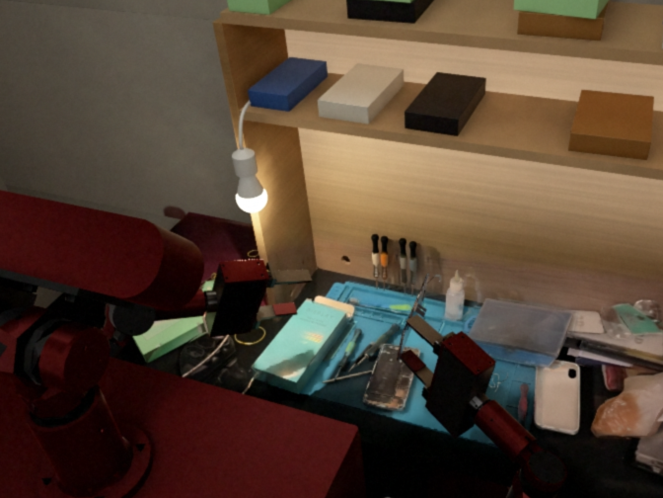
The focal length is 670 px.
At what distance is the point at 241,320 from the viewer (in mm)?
1189

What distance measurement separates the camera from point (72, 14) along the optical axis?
158.8 cm

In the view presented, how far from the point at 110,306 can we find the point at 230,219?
2.467 feet

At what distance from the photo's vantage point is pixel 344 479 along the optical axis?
0.458 m

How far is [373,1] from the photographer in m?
0.947

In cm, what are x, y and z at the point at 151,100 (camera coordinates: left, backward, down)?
(42.1, -164.2, -34.9)

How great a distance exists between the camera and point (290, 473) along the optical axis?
442 millimetres

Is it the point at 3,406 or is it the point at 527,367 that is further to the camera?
the point at 527,367

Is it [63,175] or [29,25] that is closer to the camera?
[29,25]

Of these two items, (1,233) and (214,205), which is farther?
(214,205)

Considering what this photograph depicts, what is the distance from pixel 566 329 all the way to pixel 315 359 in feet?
1.584

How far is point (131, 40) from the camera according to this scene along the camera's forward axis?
156.0 cm

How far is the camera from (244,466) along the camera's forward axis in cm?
45.1

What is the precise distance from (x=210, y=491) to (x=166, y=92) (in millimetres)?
1314

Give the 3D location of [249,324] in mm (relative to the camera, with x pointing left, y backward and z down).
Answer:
(144, -1207, 134)

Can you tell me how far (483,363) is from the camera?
95.7 centimetres

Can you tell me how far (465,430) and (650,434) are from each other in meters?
0.329
